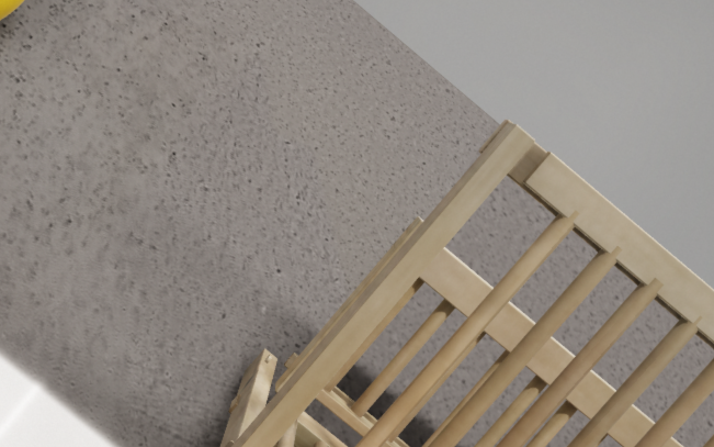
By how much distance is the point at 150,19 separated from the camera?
0.747m

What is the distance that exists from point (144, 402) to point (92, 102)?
187 millimetres

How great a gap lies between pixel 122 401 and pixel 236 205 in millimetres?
148

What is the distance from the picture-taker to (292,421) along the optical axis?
47.8 cm

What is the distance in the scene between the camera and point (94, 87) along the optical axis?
2.317 ft

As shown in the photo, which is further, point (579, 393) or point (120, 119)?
point (120, 119)

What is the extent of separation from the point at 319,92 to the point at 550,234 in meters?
0.333

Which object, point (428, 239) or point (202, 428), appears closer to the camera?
point (428, 239)

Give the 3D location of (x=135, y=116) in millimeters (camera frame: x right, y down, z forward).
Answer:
(-136, -65, 712)

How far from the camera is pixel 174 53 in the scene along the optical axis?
29.33 inches

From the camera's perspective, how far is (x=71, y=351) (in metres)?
0.632

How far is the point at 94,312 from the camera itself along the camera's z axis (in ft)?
2.125

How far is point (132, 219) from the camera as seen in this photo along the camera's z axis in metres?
0.682

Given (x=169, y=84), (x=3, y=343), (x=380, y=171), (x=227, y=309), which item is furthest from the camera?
(x=380, y=171)

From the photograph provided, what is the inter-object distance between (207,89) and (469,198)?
320 mm

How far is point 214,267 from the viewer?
69.6cm

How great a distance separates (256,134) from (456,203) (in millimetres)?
304

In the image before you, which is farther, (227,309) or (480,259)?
(480,259)

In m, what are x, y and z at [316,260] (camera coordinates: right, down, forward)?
(-0.025, 0.023, 0.733)

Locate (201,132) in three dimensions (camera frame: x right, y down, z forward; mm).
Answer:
(-98, -57, 730)

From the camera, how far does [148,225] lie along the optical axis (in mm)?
686

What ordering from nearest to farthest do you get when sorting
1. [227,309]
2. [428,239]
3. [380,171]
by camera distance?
[428,239]
[227,309]
[380,171]

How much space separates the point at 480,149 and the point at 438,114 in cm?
34.9
